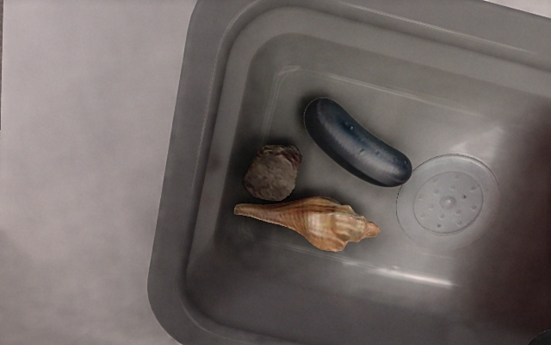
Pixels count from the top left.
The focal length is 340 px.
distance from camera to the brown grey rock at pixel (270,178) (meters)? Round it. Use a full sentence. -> The brown grey rock at pixel (270,178) sits 0.19 m from the camera.
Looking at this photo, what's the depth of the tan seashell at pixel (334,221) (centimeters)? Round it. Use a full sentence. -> In this image, the depth of the tan seashell at pixel (334,221) is roughly 19 cm.
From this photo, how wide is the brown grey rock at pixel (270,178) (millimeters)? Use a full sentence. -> The real-world width of the brown grey rock at pixel (270,178) is close to 27 mm.
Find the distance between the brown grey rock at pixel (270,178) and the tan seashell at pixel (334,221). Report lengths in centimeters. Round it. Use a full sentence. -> The brown grey rock at pixel (270,178) and the tan seashell at pixel (334,221) sit about 4 cm from each other.
